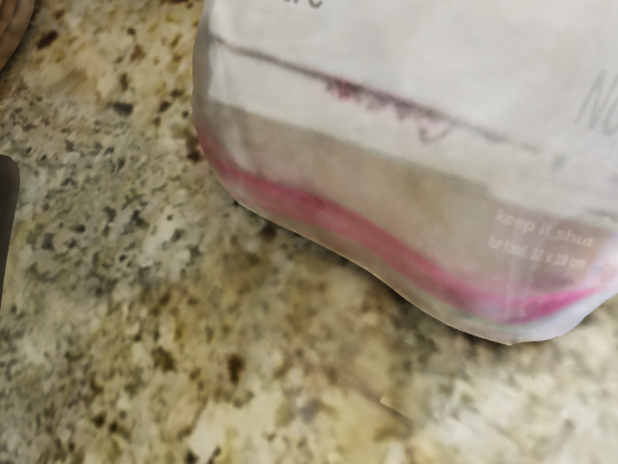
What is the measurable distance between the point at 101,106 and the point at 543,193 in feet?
0.823

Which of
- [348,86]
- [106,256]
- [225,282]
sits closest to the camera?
[348,86]

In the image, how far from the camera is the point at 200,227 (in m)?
0.214

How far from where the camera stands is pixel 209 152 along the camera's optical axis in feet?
0.641

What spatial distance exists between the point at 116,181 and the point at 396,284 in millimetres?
167

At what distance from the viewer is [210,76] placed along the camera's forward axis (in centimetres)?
17.1

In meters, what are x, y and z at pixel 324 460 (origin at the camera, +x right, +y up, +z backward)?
(0.006, -0.084, -0.159)

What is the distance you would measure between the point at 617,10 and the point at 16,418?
0.269 m

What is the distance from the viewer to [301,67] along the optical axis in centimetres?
14.5

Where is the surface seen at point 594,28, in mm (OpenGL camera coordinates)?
(65, 46, -99)

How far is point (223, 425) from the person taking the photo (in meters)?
0.175

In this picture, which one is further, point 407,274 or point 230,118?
point 230,118

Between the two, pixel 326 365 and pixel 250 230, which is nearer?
pixel 326 365

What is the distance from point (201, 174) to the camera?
227 millimetres

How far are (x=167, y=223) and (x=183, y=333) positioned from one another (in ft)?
0.188

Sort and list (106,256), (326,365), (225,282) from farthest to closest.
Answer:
(106,256)
(225,282)
(326,365)

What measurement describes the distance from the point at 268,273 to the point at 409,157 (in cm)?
8.9

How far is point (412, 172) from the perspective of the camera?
0.434 ft

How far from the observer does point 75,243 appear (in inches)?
9.26

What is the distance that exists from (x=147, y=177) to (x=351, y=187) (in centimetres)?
13.3

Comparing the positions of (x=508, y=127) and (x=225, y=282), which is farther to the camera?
(x=225, y=282)

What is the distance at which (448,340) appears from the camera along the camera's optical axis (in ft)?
0.530

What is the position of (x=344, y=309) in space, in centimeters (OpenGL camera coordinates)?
(1.4, -3.2, -17.8)
